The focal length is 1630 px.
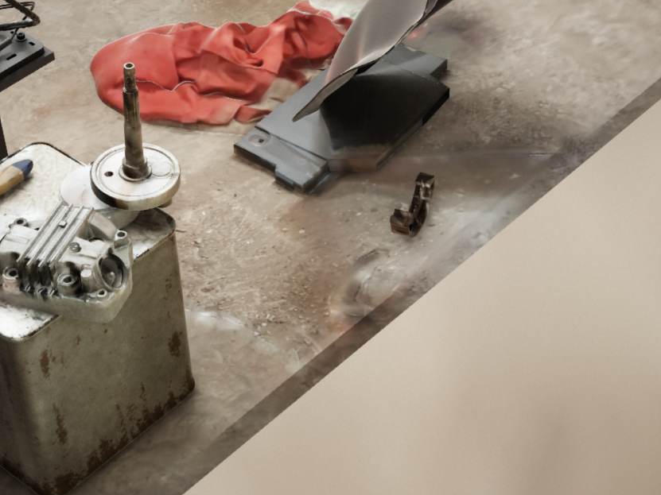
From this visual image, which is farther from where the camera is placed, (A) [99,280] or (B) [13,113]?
(B) [13,113]

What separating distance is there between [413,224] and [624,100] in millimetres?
417

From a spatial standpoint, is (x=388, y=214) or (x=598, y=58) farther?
(x=598, y=58)

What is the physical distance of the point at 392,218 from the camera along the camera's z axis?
210.1cm

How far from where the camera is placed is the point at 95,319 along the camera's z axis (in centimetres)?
168.5

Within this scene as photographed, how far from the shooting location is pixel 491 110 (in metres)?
2.354

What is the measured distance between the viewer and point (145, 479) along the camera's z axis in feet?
6.122

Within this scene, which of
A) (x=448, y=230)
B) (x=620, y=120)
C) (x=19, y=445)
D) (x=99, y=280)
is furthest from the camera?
(x=620, y=120)

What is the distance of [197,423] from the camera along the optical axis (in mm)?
1927

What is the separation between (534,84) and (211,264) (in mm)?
592

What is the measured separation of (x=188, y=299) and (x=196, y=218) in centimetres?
15.7

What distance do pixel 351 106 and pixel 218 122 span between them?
0.631ft

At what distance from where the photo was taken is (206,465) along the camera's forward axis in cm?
187.9

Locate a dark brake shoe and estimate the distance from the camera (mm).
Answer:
(423,194), 2176 mm

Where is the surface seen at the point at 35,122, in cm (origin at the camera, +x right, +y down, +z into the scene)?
(-42.6, -18.0, 235.8)

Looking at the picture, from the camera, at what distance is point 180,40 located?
7.867ft

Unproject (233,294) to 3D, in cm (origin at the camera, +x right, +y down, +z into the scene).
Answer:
(-12.4, 6.0, 208.6)

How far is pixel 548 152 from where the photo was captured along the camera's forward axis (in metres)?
2.279

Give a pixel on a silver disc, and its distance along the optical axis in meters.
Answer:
(152, 183), 1.777 meters
